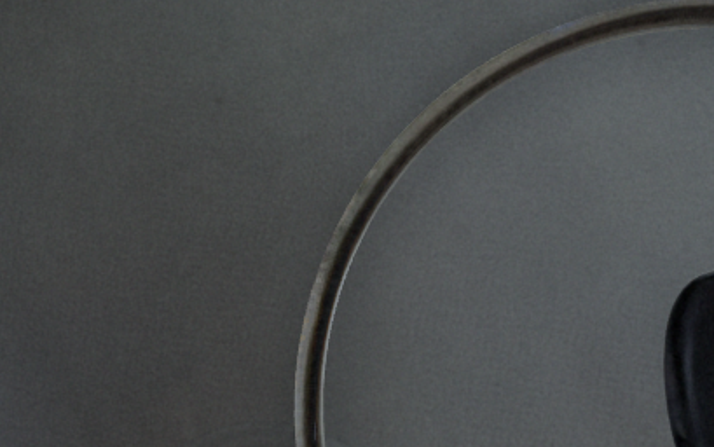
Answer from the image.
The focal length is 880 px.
the point at (x=456, y=95) camera range: 222mm.
foreground pick, the point at (x=536, y=41) vs the point at (x=681, y=343): The point at (x=681, y=343).
distance camera to the point at (x=320, y=435): 223mm.
